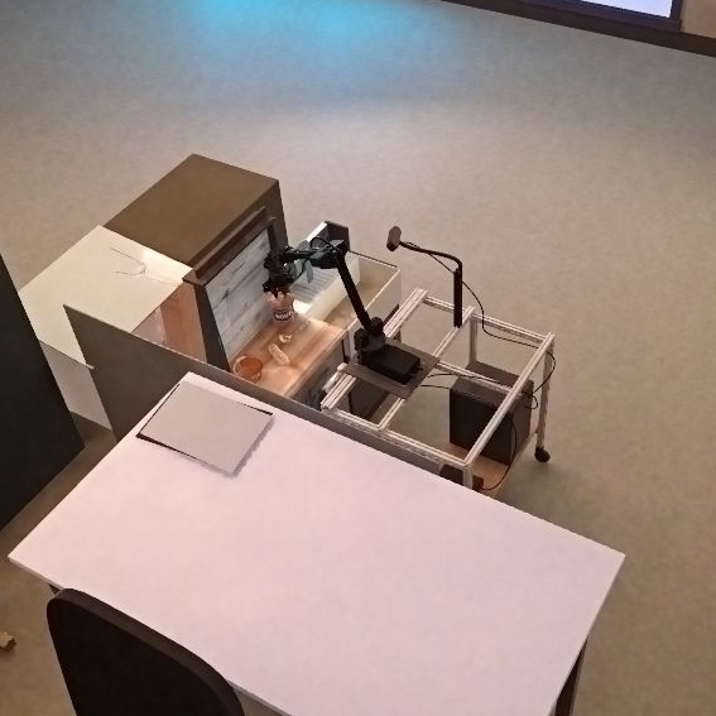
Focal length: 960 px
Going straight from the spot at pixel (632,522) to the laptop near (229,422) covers 139 centimetres.
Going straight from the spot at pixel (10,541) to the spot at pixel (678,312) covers 262 centimetres.
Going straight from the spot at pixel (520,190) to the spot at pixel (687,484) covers 177 centimetres.
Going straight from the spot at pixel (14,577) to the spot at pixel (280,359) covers 114 centimetres.
